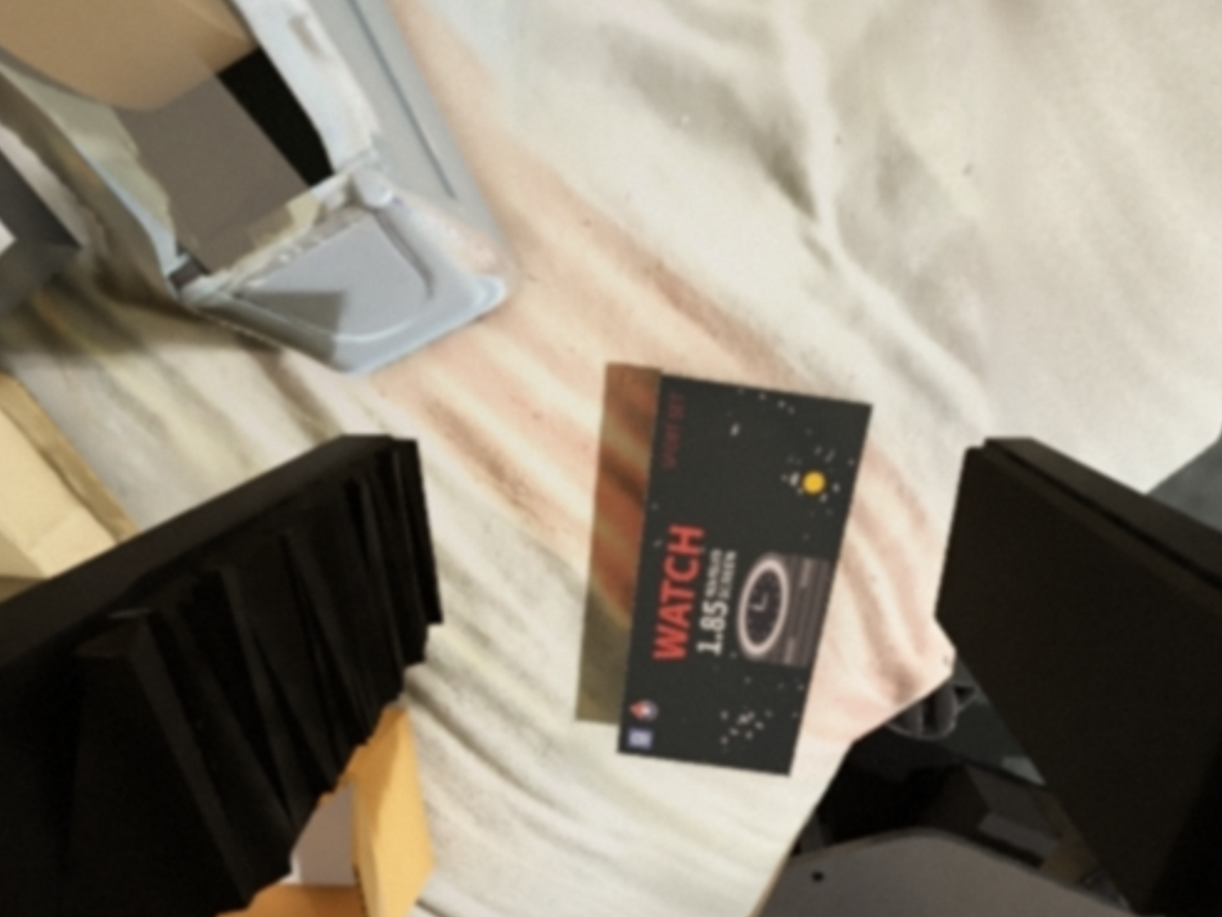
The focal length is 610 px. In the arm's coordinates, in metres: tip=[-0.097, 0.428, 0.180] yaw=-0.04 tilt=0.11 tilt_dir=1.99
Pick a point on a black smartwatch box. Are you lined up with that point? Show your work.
Black smartwatch box: at (717, 459)
Spot straight below the gripper: (709, 393)
Gap right in the image: about 0.004 m
Gap up in the image: about -0.029 m
Image right, in the arm's axes = (cos(yaw), sin(yaw)) = (cos(-0.04), sin(-0.04)) = (0.999, -0.040)
Image up, in the arm's axes = (-sin(yaw), cos(yaw)) = (0.040, 0.999)
Move = gap right * image right + gap up * image up = 0.004 * (0.999, -0.040) + (-0.029) * (0.040, 0.999) = (0.003, -0.029) m
Target = tip + move = (-0.097, 0.428) + (0.003, -0.029) = (-0.094, 0.399) m
Distance to move = sqrt(0.003^2 + (-0.029)^2) = 0.029 m
Lined up (within 0.02 m)? 0.029 >= 0.02, so no
